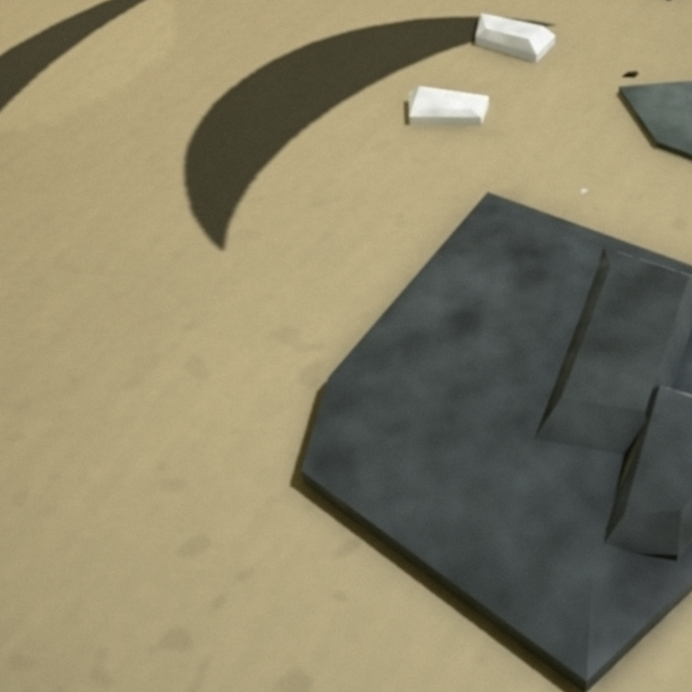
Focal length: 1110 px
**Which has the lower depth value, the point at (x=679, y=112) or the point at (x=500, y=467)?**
point at (x=500, y=467)

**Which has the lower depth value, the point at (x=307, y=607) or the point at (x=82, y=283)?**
point at (x=307, y=607)

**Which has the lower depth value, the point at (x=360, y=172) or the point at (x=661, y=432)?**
point at (x=661, y=432)

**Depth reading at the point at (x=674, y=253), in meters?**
0.198

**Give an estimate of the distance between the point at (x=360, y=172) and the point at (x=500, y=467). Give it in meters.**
0.089

